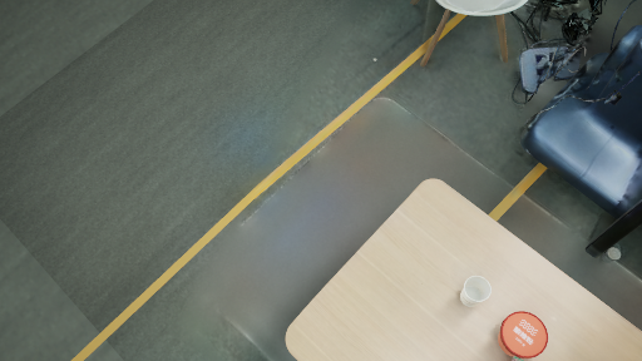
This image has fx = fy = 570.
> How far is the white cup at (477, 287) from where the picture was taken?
1.62 m
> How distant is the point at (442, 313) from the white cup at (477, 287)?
0.12 m
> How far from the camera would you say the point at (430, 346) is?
1.57 m
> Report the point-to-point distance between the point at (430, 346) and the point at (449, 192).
0.47 m
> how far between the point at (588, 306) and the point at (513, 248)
0.25 m
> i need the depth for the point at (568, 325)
1.58 m
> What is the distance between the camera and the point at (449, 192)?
1.76 m
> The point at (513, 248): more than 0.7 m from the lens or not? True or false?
true
